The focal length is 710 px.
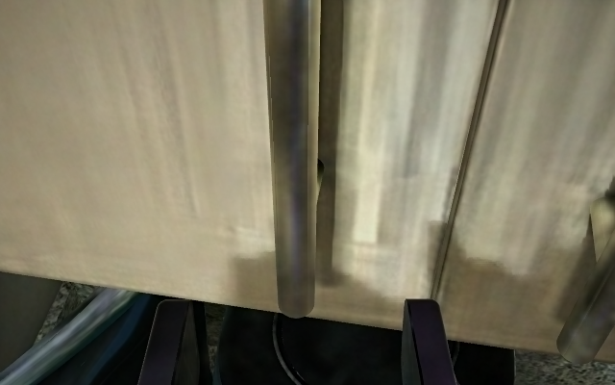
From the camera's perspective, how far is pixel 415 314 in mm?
140

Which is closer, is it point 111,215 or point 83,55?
point 83,55

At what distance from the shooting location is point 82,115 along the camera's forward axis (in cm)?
22.0

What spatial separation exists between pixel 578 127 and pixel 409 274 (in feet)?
0.283

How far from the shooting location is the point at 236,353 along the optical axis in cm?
57.2

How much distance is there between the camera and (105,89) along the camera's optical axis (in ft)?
0.687

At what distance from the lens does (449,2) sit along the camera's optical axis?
6.64 inches

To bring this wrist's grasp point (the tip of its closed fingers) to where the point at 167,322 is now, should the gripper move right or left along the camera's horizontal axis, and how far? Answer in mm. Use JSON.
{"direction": "left", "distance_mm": 26}

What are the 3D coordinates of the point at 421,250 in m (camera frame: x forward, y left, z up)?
(0.241, -0.039, -0.020)

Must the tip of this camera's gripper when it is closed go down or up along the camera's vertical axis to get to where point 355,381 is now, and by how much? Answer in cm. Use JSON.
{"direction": "down", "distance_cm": 11.4}

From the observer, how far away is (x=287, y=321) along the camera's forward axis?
0.573 m

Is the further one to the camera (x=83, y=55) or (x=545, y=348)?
(x=545, y=348)

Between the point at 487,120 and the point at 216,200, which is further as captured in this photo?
the point at 216,200

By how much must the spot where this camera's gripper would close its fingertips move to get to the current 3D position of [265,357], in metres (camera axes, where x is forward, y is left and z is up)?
(0.415, 0.032, -0.103)

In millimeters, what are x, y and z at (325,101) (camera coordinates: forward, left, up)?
(199, -5, 25)

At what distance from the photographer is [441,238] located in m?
0.234

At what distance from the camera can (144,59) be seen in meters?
0.198

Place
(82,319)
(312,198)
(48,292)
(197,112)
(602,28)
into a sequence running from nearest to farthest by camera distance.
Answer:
(602,28) → (312,198) → (197,112) → (82,319) → (48,292)

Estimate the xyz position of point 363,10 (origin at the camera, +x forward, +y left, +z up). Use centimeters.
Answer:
(17.4, -1.4, 4.5)

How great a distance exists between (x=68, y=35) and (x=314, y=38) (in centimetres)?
8.3

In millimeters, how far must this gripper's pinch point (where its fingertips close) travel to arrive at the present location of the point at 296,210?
42

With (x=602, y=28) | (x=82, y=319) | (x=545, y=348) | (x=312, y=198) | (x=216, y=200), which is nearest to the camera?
(x=602, y=28)

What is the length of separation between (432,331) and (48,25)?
13.4 centimetres

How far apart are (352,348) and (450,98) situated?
39.1 centimetres

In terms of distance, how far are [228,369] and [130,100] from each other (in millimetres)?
392

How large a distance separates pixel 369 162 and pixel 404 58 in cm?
4.0

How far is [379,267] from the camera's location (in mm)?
252
